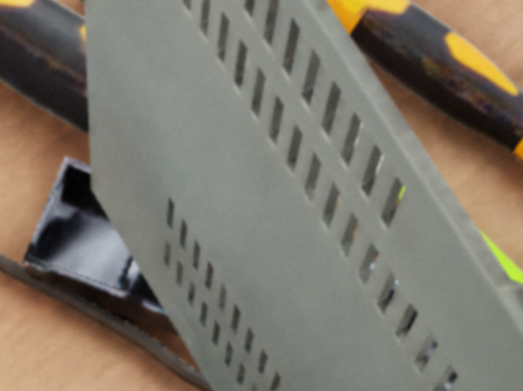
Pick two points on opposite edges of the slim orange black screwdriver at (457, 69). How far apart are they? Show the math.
True size ≈ 2.1 cm
Edge pixels: (431, 106), (475, 47)
Apparent size = √((475 - 431)² + (106 - 47)²) = 74 px
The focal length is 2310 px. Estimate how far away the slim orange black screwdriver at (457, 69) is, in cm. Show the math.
Distance = focal length × true size / apparent size = 2310 × 2.1 / 74 = 65.6 cm
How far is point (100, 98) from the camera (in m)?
0.46
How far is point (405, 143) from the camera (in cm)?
27.6
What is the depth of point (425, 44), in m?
0.66
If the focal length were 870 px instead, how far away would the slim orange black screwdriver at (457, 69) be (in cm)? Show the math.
Distance = focal length × true size / apparent size = 870 × 2.1 / 74 = 24.7 cm
